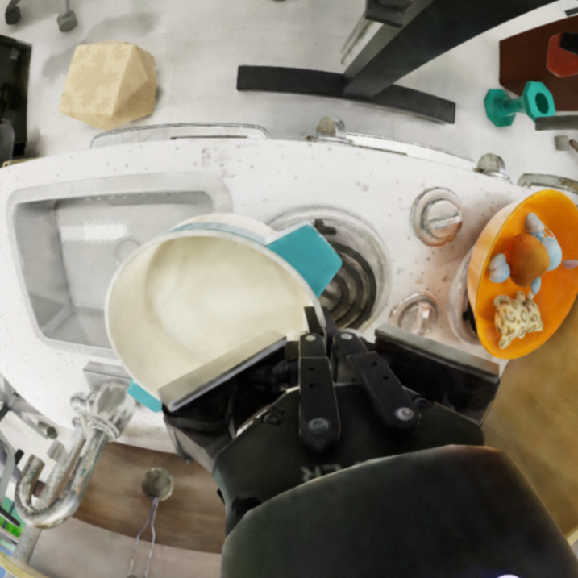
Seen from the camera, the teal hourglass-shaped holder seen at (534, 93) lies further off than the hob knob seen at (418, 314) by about 8 inches.
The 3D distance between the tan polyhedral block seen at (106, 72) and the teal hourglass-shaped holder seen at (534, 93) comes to 42 inches.
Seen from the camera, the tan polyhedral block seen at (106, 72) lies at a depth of 17 inches.
